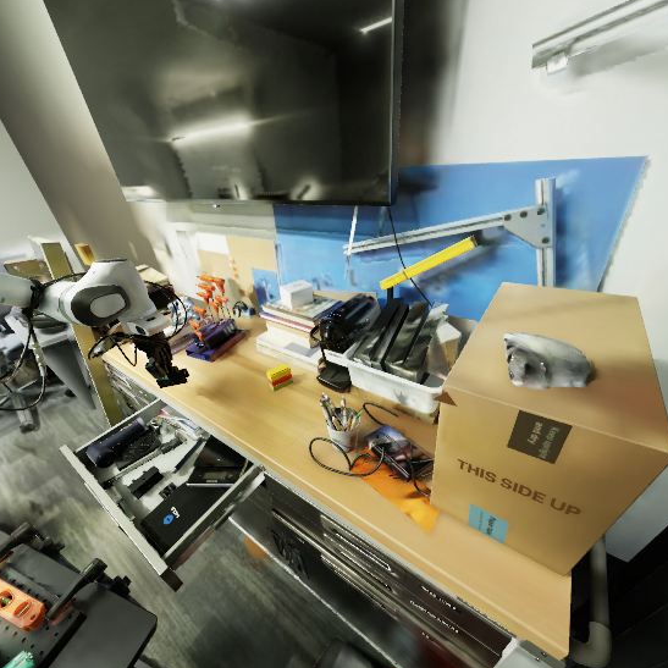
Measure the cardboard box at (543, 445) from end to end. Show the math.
Real size ≈ 50.4 cm
Edges: (490, 537), (632, 296)
Apparent size = √((632 - 490)² + (537 - 296)²) = 280 px
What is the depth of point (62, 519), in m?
1.577
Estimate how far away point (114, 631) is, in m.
0.548
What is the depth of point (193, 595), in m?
1.255
